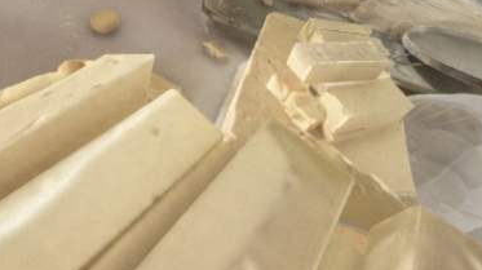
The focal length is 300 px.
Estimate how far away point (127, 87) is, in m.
0.06
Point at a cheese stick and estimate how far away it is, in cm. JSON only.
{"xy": [341, 66], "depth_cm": 15.4}
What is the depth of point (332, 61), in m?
0.15
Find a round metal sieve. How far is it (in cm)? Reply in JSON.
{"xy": [481, 67], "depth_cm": 41.8}
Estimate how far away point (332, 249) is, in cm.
4.7
